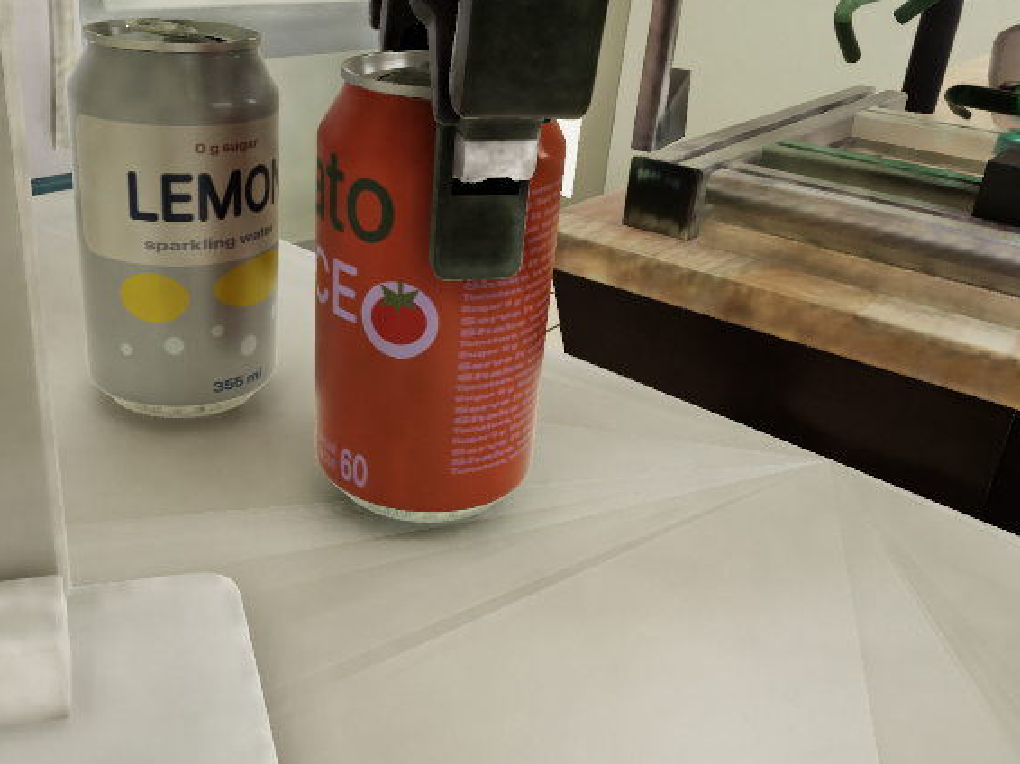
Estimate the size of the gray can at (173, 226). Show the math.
Real span ≈ 12.6 cm
Edge pixels: (173, 19), (173, 418)
Span in pixels = 418 - 19 = 399 px
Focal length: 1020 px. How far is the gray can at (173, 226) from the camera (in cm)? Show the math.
Distance = focal length · real span / span in pixels = 1020 · 12.6 / 399 = 32.2 cm
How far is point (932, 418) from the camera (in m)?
0.476
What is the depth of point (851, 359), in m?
0.492
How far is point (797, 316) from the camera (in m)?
0.486
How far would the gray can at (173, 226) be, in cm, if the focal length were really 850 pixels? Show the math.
Distance = focal length · real span / span in pixels = 850 · 12.6 / 399 = 26.8 cm
